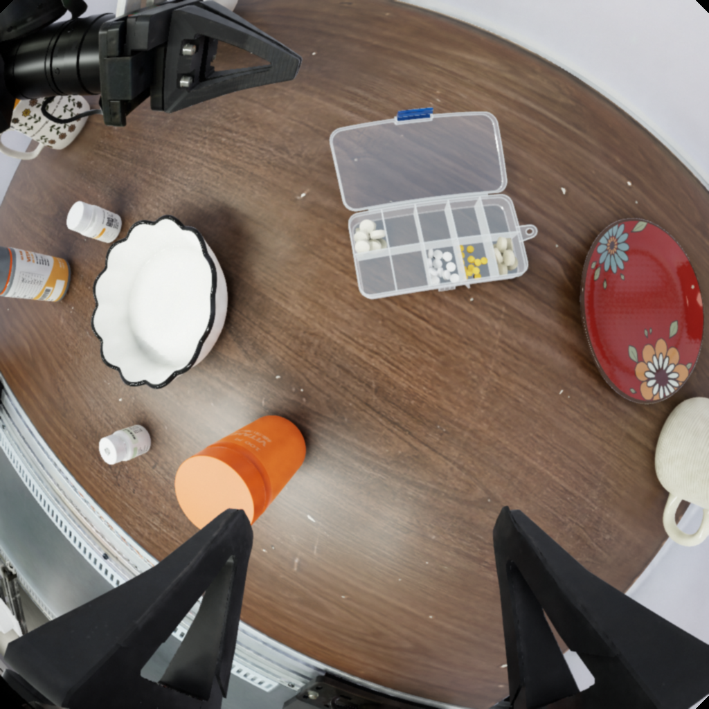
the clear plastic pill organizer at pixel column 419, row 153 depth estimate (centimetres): 22.1
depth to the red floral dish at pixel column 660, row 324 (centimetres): 21.5
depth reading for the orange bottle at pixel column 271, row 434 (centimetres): 22.0
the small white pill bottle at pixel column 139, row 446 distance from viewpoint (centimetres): 26.4
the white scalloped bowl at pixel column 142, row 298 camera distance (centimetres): 27.2
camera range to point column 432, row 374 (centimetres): 25.1
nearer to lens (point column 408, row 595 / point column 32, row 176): point column 408, row 595
